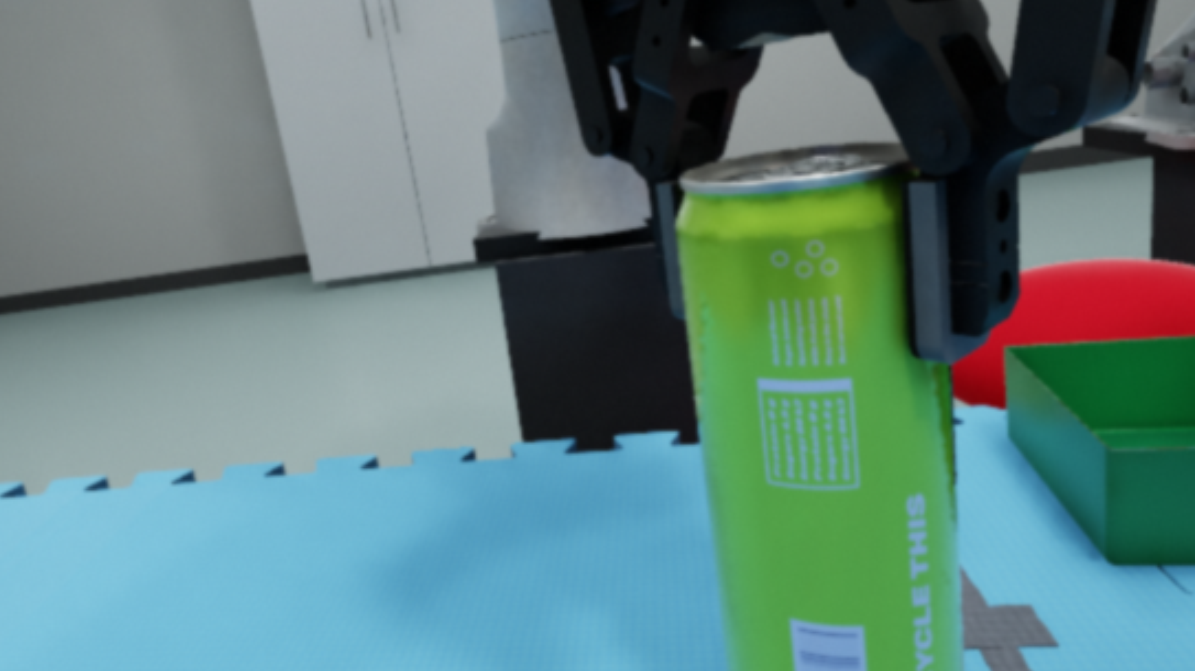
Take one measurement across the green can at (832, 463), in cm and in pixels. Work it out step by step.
Real size ≈ 5.5 cm
Endpoints: (704, 478), (954, 449)
Apparent size = √((954 − 704)² + (478 − 449)²) = 252 px
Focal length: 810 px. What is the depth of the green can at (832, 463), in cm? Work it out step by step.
Depth = focal length × real size / apparent size = 810 × 5.5 / 252 = 17.7 cm
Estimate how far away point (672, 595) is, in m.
0.301
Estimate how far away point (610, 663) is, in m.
0.270
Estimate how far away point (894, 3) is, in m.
0.146
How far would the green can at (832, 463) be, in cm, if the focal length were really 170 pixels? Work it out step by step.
Depth = focal length × real size / apparent size = 170 × 5.5 / 252 = 3.7 cm
